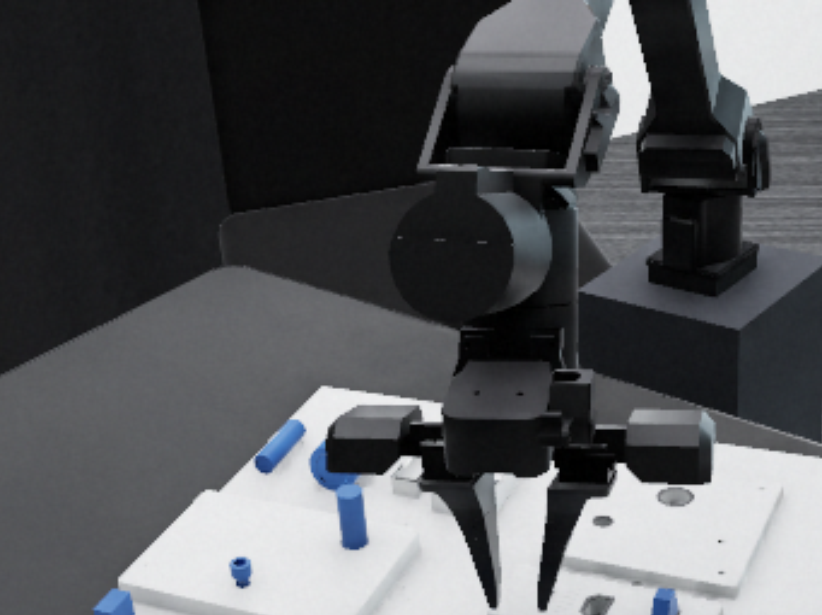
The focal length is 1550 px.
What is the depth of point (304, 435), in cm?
106.7
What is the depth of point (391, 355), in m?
1.16
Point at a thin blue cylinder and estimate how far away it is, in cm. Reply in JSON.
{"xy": [266, 466], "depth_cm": 102.6}
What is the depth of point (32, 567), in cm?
98.2
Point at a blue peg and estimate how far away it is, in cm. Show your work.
Pixel: (350, 495)
Opposite edges: (348, 484), (355, 549)
Size in the image = √((355 - 348)² + (549 - 484)²) = 65 px
Real size ≈ 4.0 cm
Depth = focal length · real size / size in the image = 1550 · 4.0 / 65 = 95.4 cm
